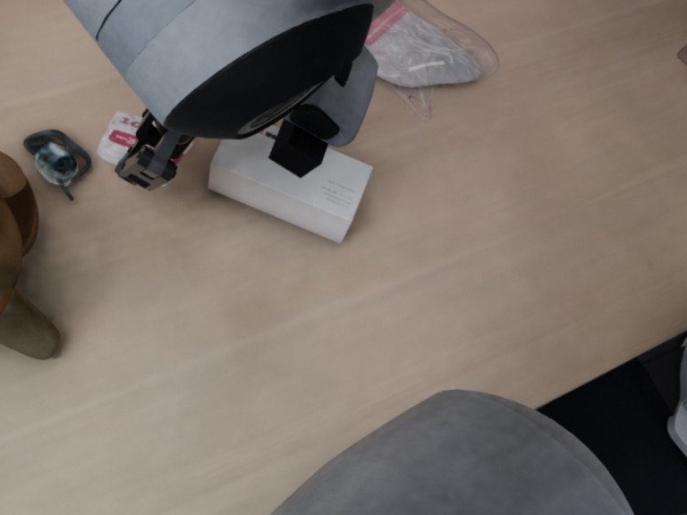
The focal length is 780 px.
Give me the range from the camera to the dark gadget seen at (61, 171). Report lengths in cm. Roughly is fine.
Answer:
64 cm
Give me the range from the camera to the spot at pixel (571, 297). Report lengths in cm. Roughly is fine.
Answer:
72 cm
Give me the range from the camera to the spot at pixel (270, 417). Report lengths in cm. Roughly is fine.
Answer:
62 cm
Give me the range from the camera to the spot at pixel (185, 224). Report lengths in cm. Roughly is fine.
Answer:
67 cm
